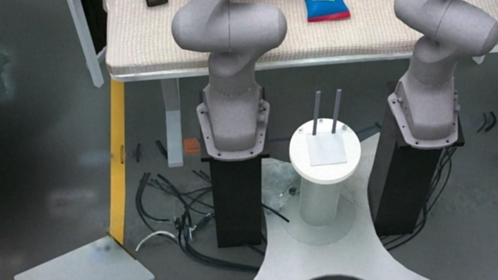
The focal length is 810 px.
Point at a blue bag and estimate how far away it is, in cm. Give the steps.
Pixel: (322, 8)
Edges: (306, 7), (343, 1)
Apparent size = √((343 − 306)² + (7 − 1)²) = 37 px
Real size ≈ 10.8 cm
Depth = focal length × real size / apparent size = 810 × 10.8 / 37 = 236.4 cm
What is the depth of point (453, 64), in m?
1.95
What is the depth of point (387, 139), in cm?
230.1
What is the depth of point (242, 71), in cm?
188.6
